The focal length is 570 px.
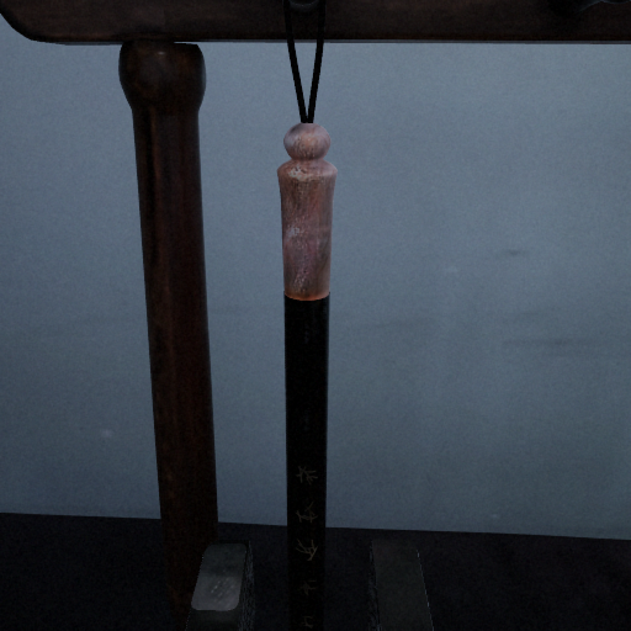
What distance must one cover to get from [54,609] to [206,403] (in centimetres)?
34.1

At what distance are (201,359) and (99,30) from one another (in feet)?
0.20

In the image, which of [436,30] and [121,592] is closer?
[436,30]

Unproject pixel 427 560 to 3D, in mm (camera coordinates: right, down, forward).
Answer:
(80, 177, 412)

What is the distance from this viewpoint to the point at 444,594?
385 millimetres

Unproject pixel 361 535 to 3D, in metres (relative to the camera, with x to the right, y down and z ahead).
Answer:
(0.035, 0.167, 0.433)

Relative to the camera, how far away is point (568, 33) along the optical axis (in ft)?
0.30

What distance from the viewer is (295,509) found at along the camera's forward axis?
0.376 feet

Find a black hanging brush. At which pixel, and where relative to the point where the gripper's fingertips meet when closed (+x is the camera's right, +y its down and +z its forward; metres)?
[311,354], offset (0.000, -0.042, -0.003)

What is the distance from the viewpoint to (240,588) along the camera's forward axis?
92 millimetres

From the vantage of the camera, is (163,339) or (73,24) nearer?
(73,24)

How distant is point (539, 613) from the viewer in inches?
14.65

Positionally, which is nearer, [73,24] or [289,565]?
[73,24]

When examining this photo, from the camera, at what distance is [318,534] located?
4.62 inches

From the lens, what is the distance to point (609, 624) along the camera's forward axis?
1.197 ft

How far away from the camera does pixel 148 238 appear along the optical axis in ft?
0.34

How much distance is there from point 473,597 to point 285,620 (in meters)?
0.13
